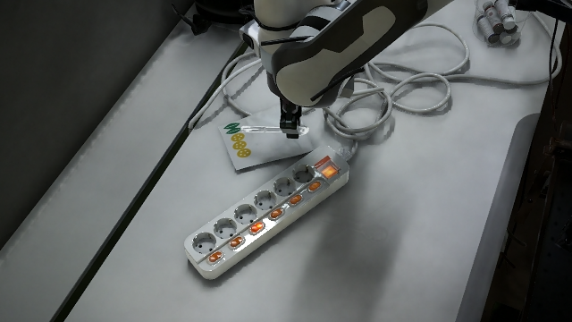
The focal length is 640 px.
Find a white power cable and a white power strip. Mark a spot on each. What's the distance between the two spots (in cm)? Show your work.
White power cable: at (356, 138), depth ~ 117.9 cm
White power strip: at (276, 207), depth ~ 107.4 cm
Gap in the image plane ~ 18.6 cm
Depth gap = 117.9 - 107.4 = 10.5 cm
Distance = sqrt(gap in the image plane**2 + depth gap**2) = sqrt(18.6**2 + 10.5**2) = 21.4 cm
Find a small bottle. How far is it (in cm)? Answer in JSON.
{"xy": [504, 12], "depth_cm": 129.5}
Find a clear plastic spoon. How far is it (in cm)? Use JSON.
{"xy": [248, 130], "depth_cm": 114.1}
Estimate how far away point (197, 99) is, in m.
1.266
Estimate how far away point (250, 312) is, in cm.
100.6
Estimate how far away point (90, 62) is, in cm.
114.9
